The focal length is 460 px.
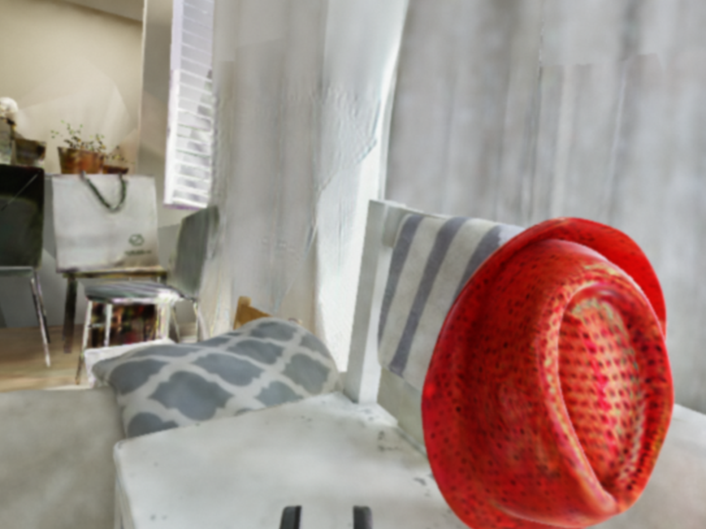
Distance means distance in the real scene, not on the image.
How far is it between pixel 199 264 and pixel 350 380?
1.532 meters

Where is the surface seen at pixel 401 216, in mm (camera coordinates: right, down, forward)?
(49, -50, 482)

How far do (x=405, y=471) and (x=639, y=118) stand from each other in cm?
59.1

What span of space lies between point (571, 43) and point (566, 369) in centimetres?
62.9

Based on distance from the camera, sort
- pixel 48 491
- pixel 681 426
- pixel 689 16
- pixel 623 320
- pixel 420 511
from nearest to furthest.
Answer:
pixel 623 320, pixel 420 511, pixel 681 426, pixel 48 491, pixel 689 16

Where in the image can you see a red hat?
(581, 377)

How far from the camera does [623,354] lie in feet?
1.027

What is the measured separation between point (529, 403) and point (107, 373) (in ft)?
2.035

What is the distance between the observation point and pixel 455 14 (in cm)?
93.3

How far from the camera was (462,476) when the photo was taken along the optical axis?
35.2cm

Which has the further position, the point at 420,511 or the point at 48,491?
the point at 48,491

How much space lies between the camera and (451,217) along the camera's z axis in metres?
0.430

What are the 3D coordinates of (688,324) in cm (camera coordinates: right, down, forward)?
(48.0, 8.6, 68.0)

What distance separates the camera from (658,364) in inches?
12.12

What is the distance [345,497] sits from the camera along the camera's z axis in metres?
0.406

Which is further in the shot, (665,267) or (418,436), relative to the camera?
(665,267)

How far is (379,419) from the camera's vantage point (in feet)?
1.749

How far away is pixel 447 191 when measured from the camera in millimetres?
988

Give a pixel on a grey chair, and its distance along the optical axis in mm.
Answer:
(163, 299), 1947 mm
